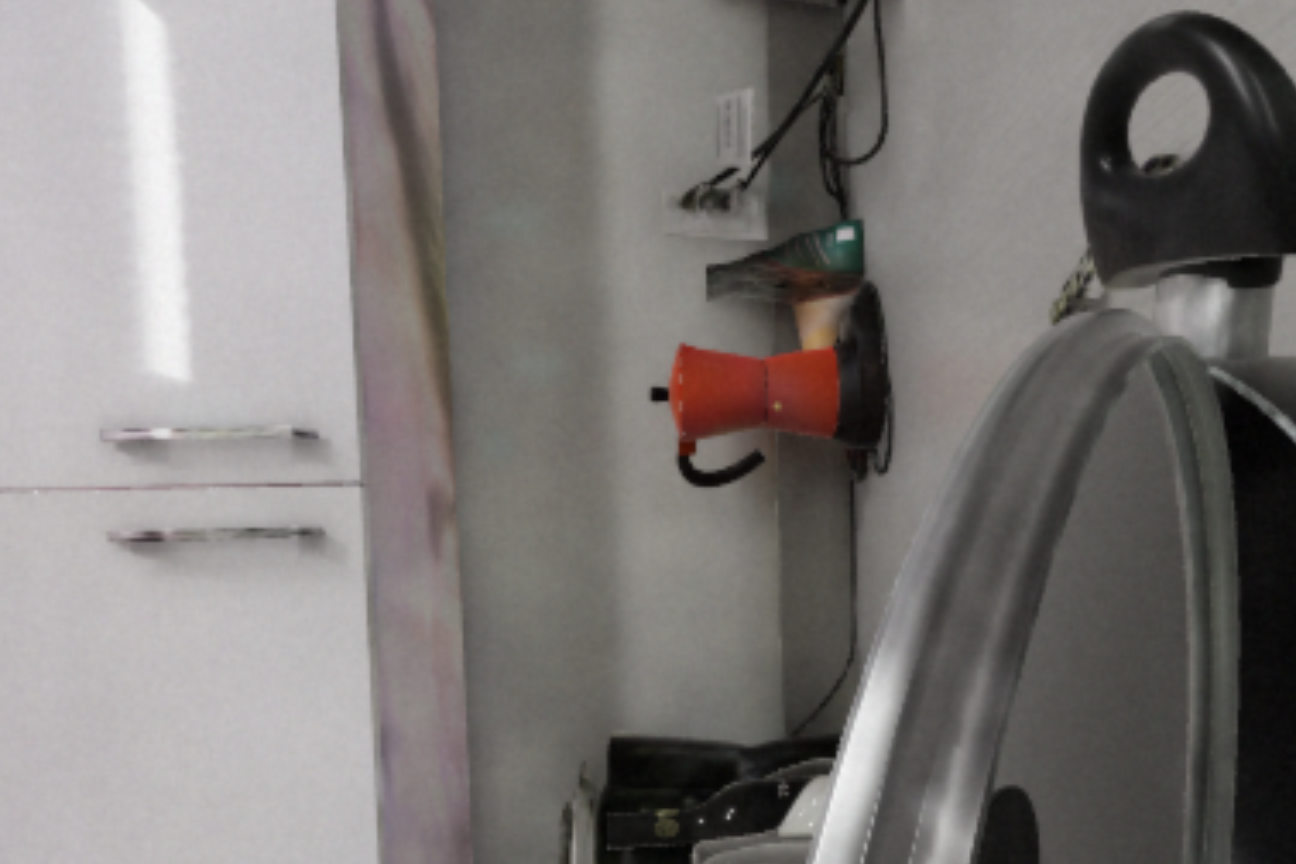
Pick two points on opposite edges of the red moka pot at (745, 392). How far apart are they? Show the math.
Real size ~ 17.6 cm
Opposite edges: (672, 414), (839, 414)
Size in the image = 839 - 672 = 167 px
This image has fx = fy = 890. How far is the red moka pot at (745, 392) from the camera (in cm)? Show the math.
Distance = focal length * real size / size in the image = 890 * 17.6 / 167 = 93.8 cm
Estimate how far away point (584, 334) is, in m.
1.11
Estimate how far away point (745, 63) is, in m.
1.12
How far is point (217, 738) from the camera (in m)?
0.76
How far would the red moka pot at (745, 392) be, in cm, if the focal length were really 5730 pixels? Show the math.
Distance = focal length * real size / size in the image = 5730 * 17.6 / 167 = 603.9 cm
